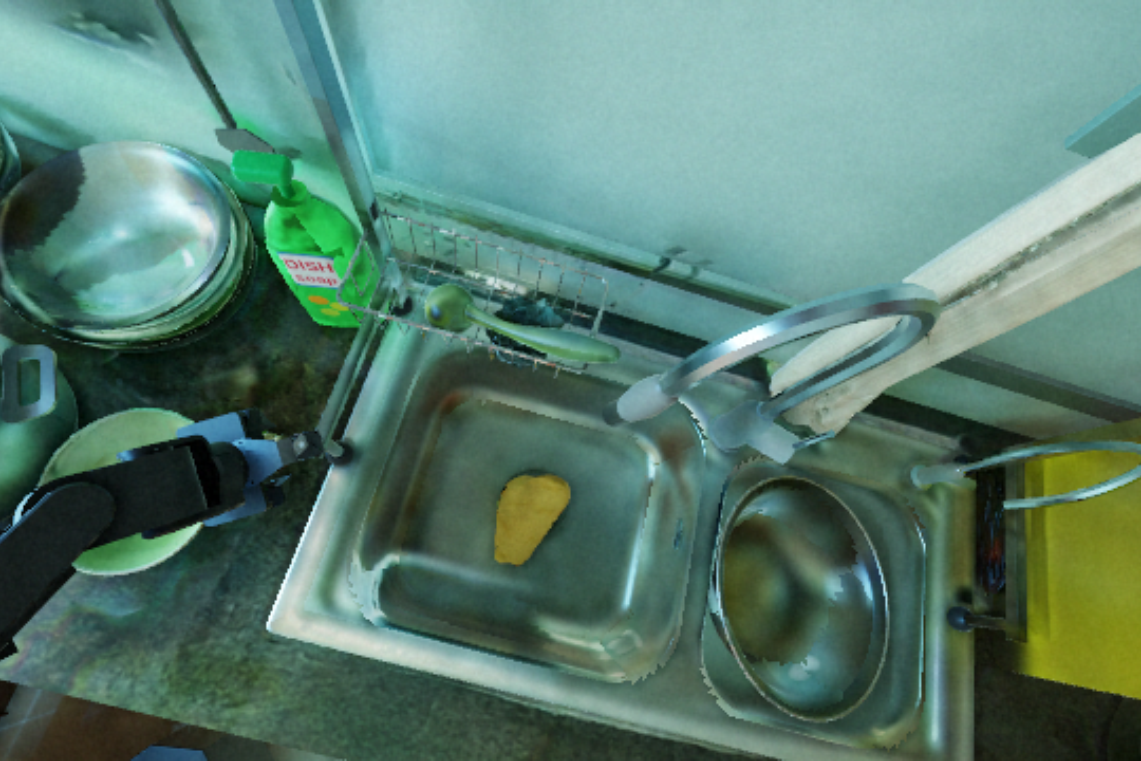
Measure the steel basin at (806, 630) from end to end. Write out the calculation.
True size ≈ 29.7 cm
Endpoints: (745, 490), (855, 709)
Apparent size = √((855 − 745)² + (709 − 490)²) = 245 px
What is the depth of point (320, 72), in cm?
37.8
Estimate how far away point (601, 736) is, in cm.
63.0
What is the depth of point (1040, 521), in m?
0.714
